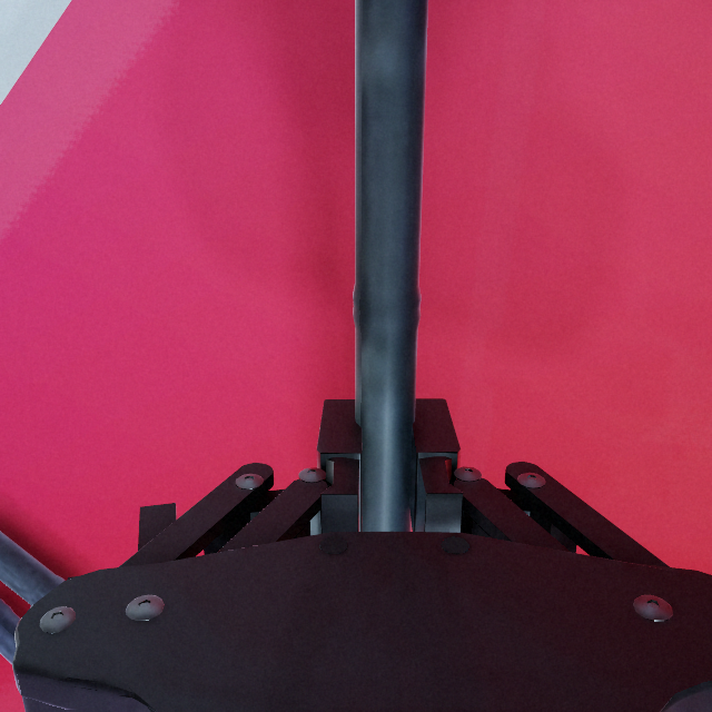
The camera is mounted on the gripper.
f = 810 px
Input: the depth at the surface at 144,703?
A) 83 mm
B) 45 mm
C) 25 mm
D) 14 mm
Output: A)
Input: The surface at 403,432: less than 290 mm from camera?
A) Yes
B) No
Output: A)
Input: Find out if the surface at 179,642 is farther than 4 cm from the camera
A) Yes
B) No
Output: A)
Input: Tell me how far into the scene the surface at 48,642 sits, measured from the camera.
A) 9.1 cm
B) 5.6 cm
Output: A)
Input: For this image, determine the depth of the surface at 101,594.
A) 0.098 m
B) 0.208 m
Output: A)
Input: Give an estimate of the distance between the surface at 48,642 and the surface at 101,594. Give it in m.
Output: 0.009 m
